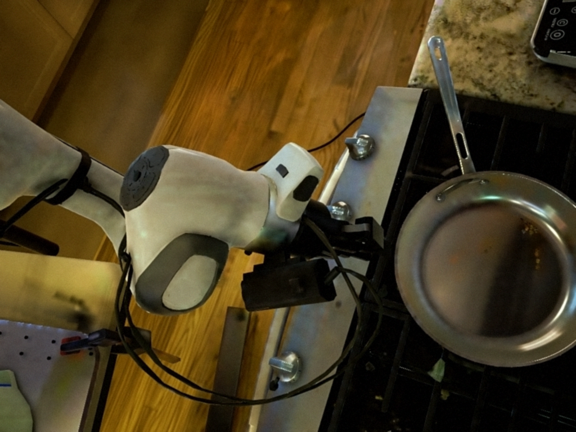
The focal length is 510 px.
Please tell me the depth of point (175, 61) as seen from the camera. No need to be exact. around 218 centimetres
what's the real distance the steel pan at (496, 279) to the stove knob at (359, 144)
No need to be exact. around 30 centimetres
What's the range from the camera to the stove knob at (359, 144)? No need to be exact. around 85 centimetres
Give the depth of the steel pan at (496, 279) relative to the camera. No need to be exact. around 73 centimetres
